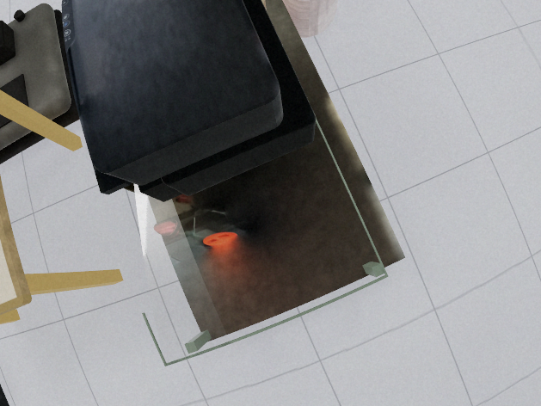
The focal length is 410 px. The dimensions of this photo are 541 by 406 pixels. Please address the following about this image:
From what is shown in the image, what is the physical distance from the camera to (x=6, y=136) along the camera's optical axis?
1206 millimetres

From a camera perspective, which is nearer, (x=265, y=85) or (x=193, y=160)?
(x=265, y=85)

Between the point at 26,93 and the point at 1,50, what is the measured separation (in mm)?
190

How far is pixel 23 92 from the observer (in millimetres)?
1193

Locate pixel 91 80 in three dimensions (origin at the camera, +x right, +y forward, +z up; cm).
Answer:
(-31.7, 65.6, 20.4)

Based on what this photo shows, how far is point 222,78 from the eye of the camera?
0.638 metres

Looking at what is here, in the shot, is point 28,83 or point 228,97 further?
point 28,83

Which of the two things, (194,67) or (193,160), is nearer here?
(194,67)

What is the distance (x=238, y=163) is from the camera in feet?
2.851

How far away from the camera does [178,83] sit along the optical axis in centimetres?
64.3

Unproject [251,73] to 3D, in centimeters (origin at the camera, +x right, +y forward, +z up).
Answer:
(-3.2, 63.5, 20.5)

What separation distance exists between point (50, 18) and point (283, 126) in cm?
107.6

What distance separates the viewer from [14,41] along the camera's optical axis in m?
1.224

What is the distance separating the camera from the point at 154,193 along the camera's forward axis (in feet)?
2.836

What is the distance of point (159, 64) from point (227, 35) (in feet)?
0.407

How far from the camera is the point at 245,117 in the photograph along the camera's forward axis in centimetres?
66.1

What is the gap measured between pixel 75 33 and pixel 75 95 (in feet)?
0.421
